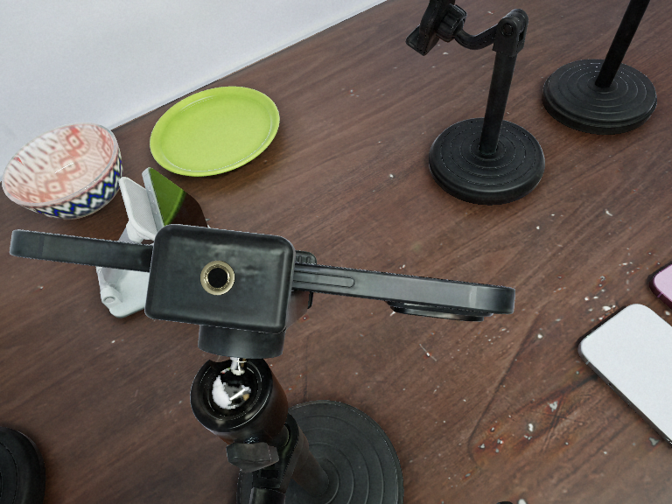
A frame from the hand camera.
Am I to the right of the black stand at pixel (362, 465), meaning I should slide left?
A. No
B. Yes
A. No
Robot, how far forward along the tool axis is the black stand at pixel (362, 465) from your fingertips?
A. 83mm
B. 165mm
B. 165mm
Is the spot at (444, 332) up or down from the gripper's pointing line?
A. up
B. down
B. down
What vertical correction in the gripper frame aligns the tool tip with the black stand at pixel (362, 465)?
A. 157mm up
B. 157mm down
B. 157mm down
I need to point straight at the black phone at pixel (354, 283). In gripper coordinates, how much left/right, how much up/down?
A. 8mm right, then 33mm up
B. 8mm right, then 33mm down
A. 8mm right, then 33mm up
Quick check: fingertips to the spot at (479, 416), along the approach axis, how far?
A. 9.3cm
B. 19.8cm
B. 19.8cm
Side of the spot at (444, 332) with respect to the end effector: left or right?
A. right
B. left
A. right
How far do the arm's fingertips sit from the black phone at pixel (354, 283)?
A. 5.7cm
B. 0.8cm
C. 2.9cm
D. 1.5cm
A. 5.7cm
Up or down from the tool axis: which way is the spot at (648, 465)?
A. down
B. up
A. down
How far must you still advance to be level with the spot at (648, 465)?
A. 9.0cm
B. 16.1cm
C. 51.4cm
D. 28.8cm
B. 16.1cm
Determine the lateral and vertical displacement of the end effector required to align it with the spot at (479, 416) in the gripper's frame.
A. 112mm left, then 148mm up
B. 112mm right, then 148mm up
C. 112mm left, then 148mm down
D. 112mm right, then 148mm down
D. 112mm right, then 148mm down
